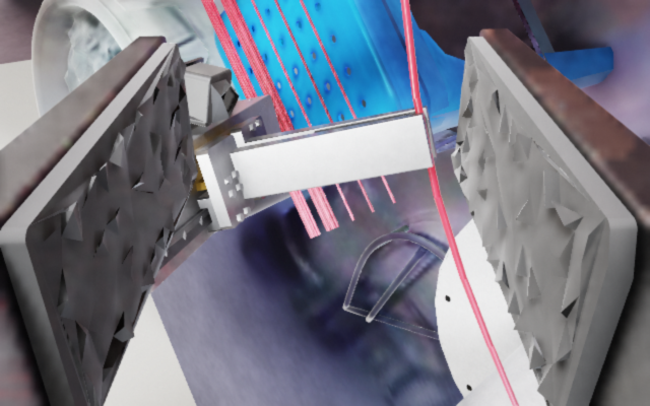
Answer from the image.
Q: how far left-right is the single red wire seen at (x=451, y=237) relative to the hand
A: right: 2.3 in
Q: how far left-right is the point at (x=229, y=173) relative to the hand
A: left: 1.7 in
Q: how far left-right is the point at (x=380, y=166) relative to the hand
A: right: 0.9 in
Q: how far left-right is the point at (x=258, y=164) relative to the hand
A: left: 1.2 in
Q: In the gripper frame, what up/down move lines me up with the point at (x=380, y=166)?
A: down: 3.3 in
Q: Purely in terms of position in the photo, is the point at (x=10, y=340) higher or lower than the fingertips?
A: lower
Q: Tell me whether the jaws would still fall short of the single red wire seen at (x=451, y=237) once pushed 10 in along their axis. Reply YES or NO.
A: NO
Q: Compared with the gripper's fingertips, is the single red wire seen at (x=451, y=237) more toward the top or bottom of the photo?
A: bottom
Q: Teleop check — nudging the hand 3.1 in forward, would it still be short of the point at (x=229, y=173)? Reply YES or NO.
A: YES
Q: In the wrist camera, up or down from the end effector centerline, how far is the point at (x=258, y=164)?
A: down: 3.5 in
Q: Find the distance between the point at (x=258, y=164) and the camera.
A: 10.7 in
